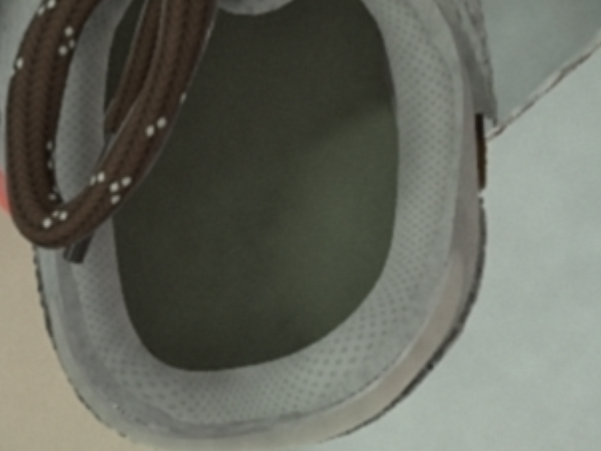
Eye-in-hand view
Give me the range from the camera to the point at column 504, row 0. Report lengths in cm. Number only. 36.9
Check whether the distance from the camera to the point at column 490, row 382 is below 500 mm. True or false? True.
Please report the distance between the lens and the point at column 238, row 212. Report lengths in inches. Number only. 6.1
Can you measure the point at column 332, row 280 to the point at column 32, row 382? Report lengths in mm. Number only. 252
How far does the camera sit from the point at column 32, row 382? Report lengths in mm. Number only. 375
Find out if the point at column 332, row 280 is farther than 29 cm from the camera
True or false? False.
